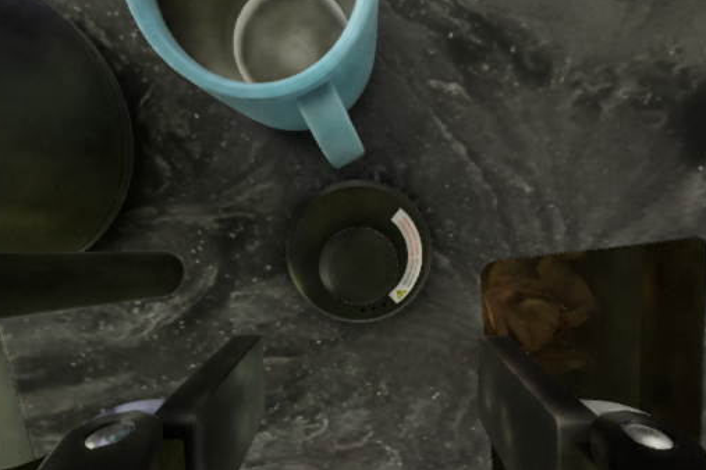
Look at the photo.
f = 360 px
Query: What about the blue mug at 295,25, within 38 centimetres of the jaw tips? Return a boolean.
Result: true
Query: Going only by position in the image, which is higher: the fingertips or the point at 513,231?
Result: the point at 513,231
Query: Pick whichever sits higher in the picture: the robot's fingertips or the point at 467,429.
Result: the robot's fingertips
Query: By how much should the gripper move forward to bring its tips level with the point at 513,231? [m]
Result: 0.120 metres
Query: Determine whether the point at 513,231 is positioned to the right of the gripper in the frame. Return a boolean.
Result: true
